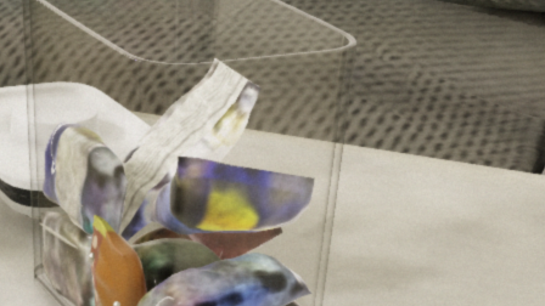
The depth of the snack wrapper located at (x=237, y=300) is 64.0 cm.
As the crow flies, the snack wrapper located at (x=237, y=300) to the point at (x=357, y=34) is 77.2 cm.
The direct distance between the point at (x=472, y=304) and the point at (x=357, y=242) works out to 8.8 cm.
From the viewpoint of this photo, the point at (x=389, y=106) is 123.1 cm away.
The range from the camera to the point at (x=357, y=242) is 82.3 cm.
Between the point at (x=357, y=34) and the point at (x=10, y=54), the one lying at greater depth is the point at (x=357, y=34).
